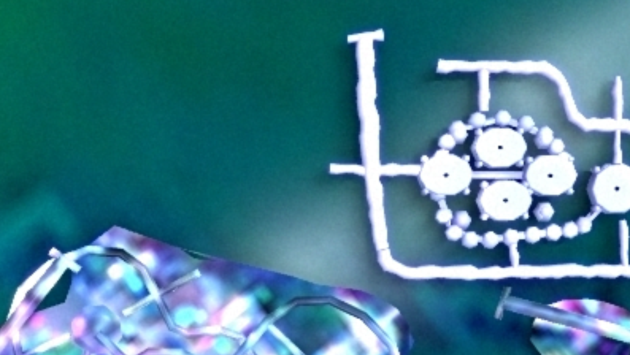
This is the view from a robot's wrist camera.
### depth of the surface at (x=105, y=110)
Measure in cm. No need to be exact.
16

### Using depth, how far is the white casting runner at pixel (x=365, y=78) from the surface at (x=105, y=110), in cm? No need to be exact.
4

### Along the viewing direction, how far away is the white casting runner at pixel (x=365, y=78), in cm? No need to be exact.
16

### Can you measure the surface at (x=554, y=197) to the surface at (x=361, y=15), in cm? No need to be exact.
4

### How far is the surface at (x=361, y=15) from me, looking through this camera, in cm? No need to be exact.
16

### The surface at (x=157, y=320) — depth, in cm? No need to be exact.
15

